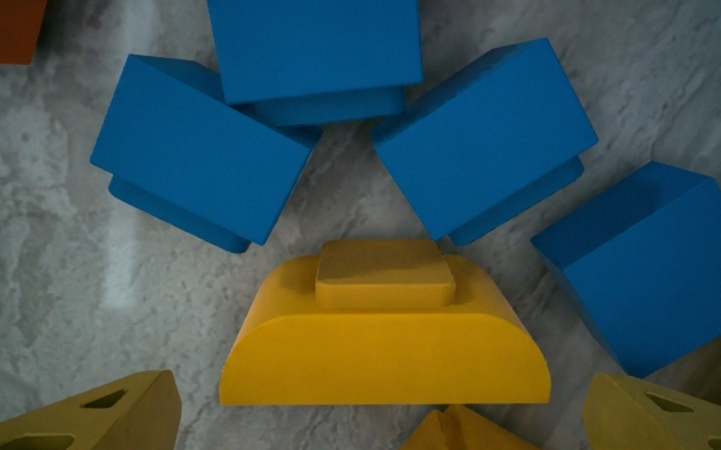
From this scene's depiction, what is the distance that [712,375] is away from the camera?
0.13 meters

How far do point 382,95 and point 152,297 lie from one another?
8.1cm

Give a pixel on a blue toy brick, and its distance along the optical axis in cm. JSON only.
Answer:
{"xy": [451, 160], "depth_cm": 7.9}

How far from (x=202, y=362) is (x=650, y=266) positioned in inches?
4.22

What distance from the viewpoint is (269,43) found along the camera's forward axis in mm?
74

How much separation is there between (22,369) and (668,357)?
15.5 centimetres

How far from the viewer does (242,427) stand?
0.13 meters

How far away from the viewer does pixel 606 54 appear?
105 millimetres

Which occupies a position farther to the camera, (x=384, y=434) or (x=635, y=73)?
(x=384, y=434)

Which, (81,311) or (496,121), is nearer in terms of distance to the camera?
(496,121)

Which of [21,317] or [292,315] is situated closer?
[292,315]

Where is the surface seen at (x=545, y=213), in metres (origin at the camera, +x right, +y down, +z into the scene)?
(0.044, -0.003, 0.115)

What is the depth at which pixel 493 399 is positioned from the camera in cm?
9.3

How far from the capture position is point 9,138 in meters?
0.11

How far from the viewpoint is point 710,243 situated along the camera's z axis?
92mm

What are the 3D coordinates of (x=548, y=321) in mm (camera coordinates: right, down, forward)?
(48, 25, 124)

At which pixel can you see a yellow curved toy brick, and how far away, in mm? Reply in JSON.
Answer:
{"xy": [428, 326], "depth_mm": 88}

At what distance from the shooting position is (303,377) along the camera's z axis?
0.298 feet

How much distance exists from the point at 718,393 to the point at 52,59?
0.607ft
